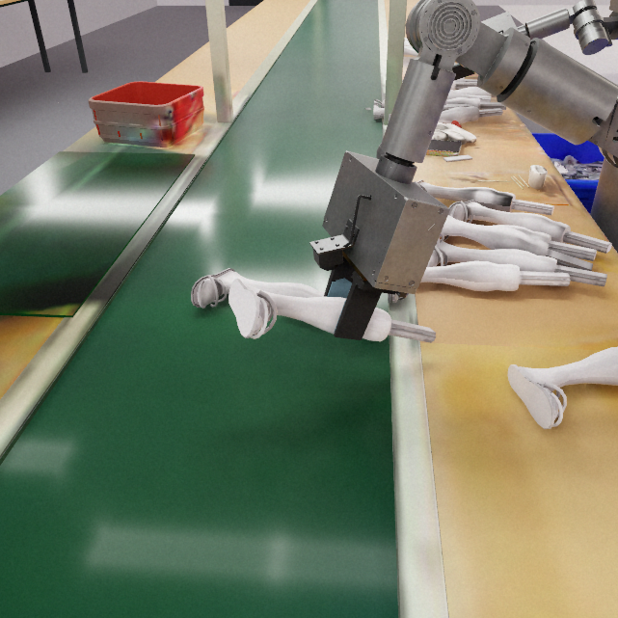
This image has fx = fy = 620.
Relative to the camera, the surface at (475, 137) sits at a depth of 1.36 m.
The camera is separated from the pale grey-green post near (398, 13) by 1.37 m.
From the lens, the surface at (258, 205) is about 1.10 m away.
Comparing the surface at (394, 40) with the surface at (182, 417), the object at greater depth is the surface at (394, 40).
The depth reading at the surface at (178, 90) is 1.48 m.
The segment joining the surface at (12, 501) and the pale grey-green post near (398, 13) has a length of 1.25 m.
